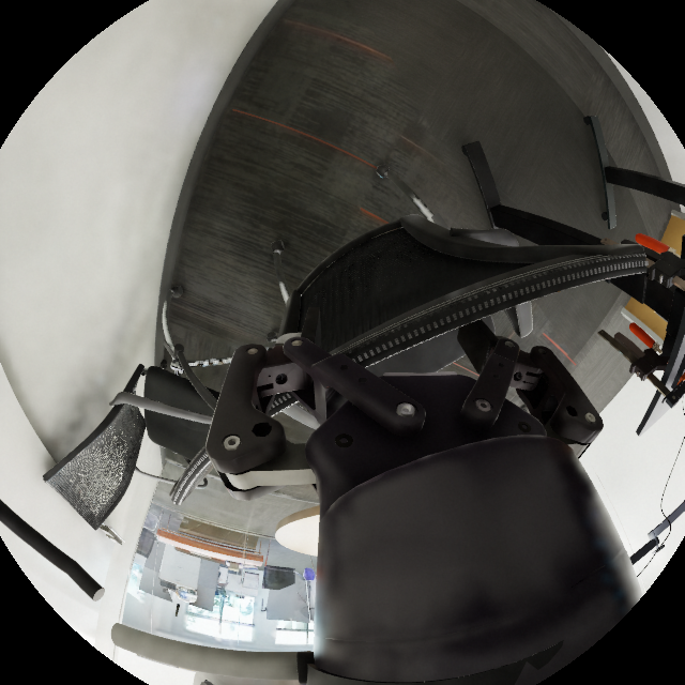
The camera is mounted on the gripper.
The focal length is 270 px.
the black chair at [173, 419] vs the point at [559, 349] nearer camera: The black chair at [173, 419]
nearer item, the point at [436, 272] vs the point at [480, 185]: The point at [436, 272]
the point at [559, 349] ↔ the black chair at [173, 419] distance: 2.081 metres
